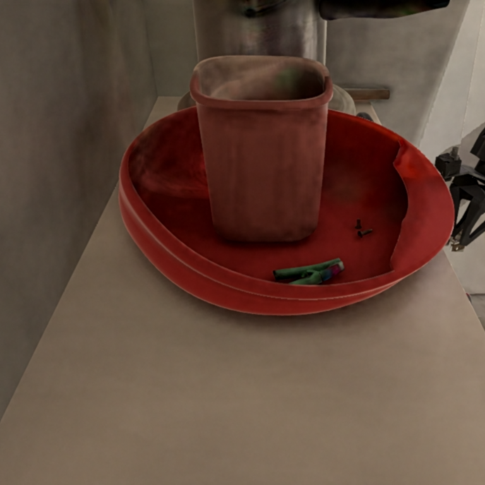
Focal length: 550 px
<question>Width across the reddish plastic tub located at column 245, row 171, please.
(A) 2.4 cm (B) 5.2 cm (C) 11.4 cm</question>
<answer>C</answer>
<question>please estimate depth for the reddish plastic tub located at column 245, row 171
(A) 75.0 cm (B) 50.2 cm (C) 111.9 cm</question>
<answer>B</answer>
